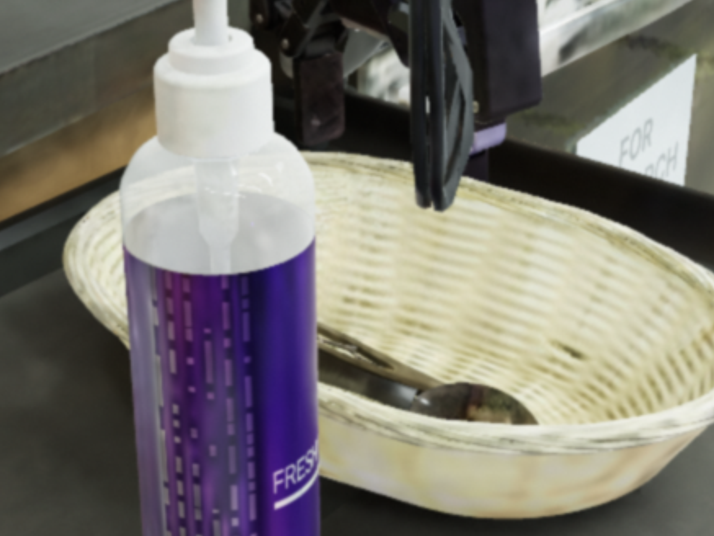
Between the spot at pixel 572,129 and the spot at pixel 102,491, what's closest to the camera?
the spot at pixel 102,491

Between the spot at pixel 329,438 and the spot at pixel 535,100, what's closest to the camera?
the spot at pixel 329,438

Between the spot at pixel 406,196 and the spot at pixel 200,394, what's closest to the camera?
the spot at pixel 200,394

How far off is the spot at pixel 626,80 from whoever took this picture? Answer in millimetres.
approx. 1283 mm

Roughly how far is the spot at pixel 329,438 from the spot at pixel 200,394 in the actual scene? Answer in millimetres.
approx. 104 mm

how far away is the spot at pixel 102,491 from the spot at pixel 535,100
Answer in millimetres.
approx. 211 mm

what is distance between the spot at pixel 626,80 and the spot at pixel 406,196
Answer in millimetres.
approx. 676 mm

